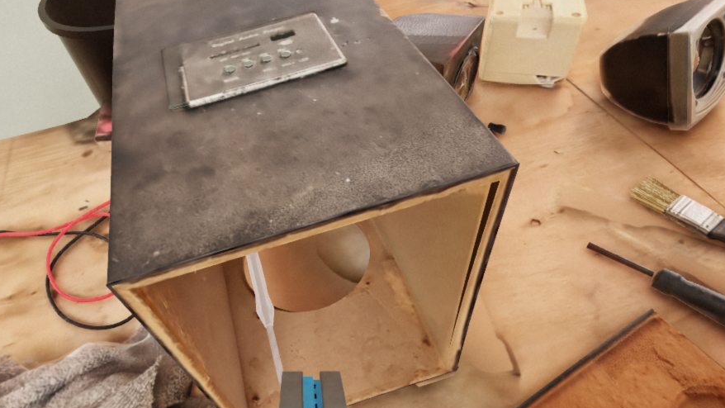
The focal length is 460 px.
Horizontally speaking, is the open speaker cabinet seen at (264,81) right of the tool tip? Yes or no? No.
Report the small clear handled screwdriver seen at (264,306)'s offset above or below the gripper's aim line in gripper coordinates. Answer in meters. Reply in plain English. The gripper's vertical error to the small clear handled screwdriver seen at (264,306), expressed in its own frame, is 0.069 m down.
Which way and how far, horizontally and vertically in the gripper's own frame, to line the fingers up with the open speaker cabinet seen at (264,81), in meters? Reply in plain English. Aligning the claw with the open speaker cabinet seen at (264,81) in the end effector's frame takes 0.019 m left and 0.094 m up.
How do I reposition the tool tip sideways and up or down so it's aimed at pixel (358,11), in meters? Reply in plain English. To aim the arm at pixel (358,11), jog it 0.030 m right and 0.133 m up.
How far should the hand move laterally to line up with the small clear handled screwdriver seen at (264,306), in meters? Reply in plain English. With respect to the gripper tips, the lateral displacement of the small clear handled screwdriver seen at (264,306) is 0.028 m left.
